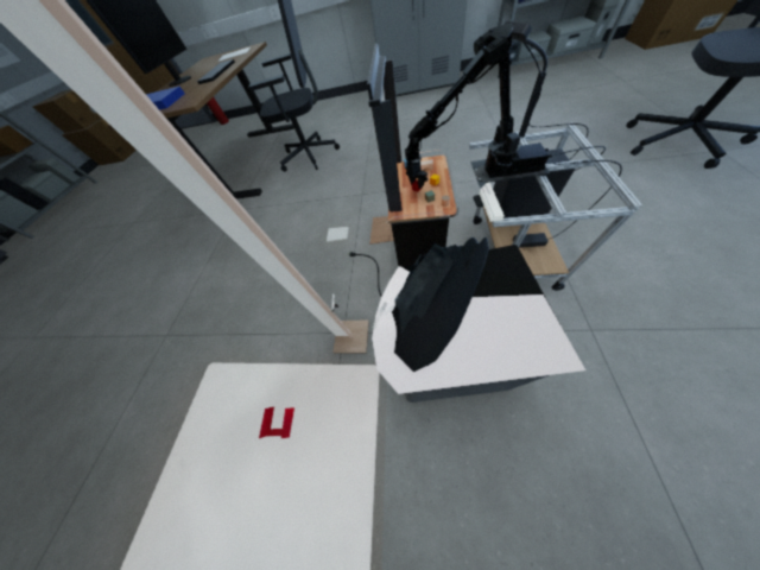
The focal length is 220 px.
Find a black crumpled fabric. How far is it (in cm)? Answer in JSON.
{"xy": [438, 286], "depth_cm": 67.5}
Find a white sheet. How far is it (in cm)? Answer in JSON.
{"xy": [477, 355], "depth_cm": 59.0}
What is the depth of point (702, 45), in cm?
123.3
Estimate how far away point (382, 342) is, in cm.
65.4
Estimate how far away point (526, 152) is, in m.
0.799
